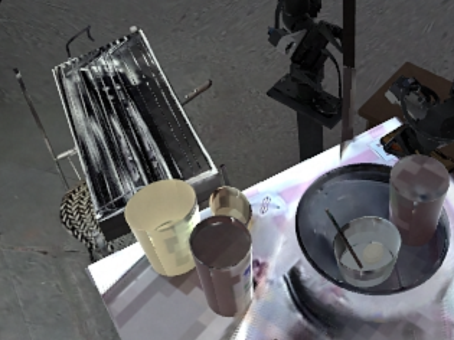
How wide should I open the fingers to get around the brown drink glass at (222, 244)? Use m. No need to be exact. 0.09
